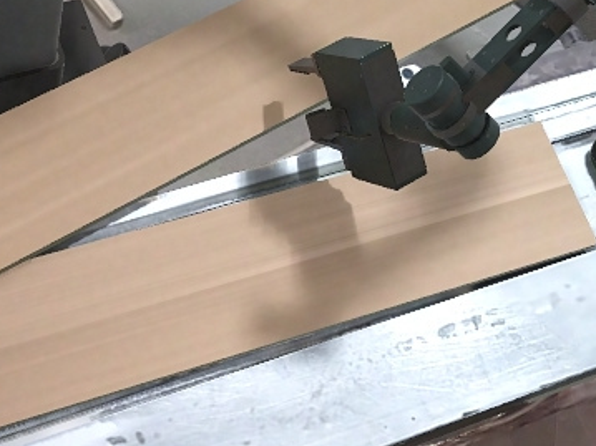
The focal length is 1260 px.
Input: What's the z-distance of the spot at [175, 221] from the camera, in m? Reply in plain English.
Output: Approximately 1.41 m.
Input: Say the depth of the spot at [447, 72]. In m, please. Reply in plain English.
Output: Around 1.16 m.
Input: From this vantage point, how far off is the spot at [191, 362], in m? Reply in plain English.
Output: Close to 1.35 m.
Input: Is the spot at [552, 37] at less than 0.8 m from the camera? (Y/N)
Output: N
Input: From where this photo was taken, how far away is the spot at [284, 113], in m? Reply in plain English.
Output: Looks like 1.48 m.
Input: What is the depth value of the spot at [92, 83], in m? Reply in plain English.
Output: Roughly 1.43 m.
